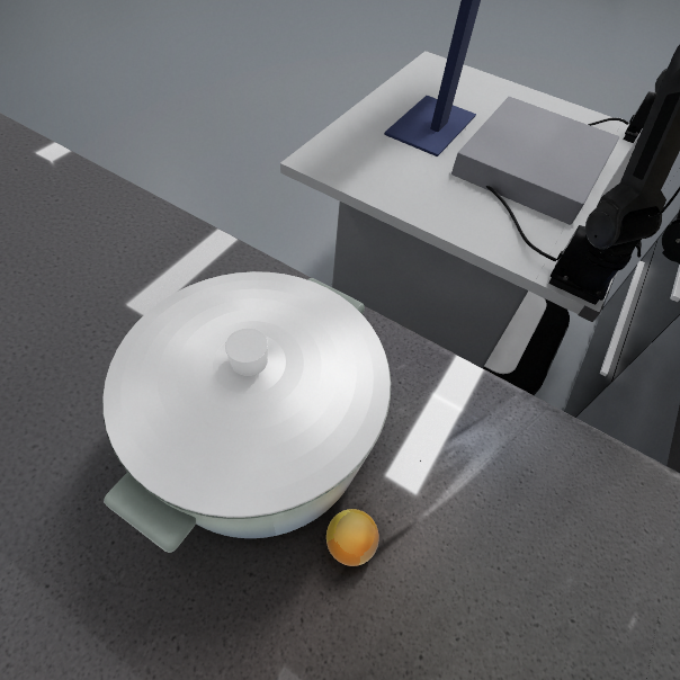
| farther from viewpoint the orange located at (354, 547) vs point (482, 365) | point (482, 365) |
| the pot lid located at (250, 385) range from camera (millimeters) | 411 |
| point-to-point distance the orange located at (354, 547)–the pot lid located at (250, 385) (millimeters) | 182 |
